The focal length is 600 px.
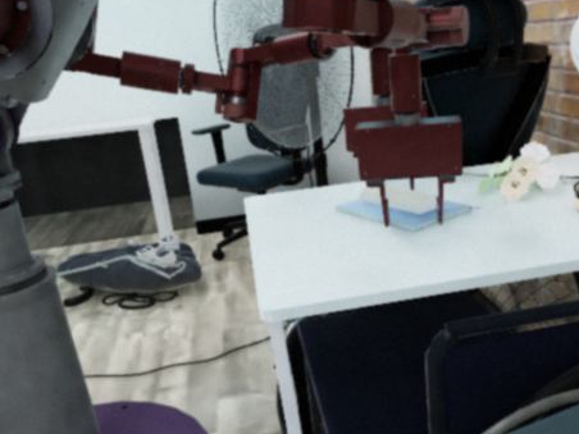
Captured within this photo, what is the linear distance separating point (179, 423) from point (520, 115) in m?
1.07

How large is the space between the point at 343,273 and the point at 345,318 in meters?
0.46

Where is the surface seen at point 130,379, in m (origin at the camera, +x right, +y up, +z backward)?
(-0.545, -0.559, -2.100)

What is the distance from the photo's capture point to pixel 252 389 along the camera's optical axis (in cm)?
193.3

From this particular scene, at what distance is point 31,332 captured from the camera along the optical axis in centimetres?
97.7

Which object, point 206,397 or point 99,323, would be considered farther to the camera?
point 99,323

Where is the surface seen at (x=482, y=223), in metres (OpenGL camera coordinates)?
(0.321, -0.011, -0.971)

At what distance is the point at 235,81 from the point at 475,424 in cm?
85.8

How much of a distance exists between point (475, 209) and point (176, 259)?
1.84 metres

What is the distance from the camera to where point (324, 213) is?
3.728ft

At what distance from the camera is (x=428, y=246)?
2.949 feet

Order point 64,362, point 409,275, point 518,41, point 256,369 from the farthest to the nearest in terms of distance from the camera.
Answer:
1. point 256,369
2. point 518,41
3. point 64,362
4. point 409,275

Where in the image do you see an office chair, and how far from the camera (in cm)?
(252, 176), 289.7 cm

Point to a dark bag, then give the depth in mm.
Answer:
(126, 275), 2720 mm

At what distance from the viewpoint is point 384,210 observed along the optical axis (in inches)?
38.01

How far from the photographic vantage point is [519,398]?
0.83 meters

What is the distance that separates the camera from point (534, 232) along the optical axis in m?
0.90

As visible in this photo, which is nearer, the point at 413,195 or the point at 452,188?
the point at 413,195

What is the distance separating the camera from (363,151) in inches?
36.37
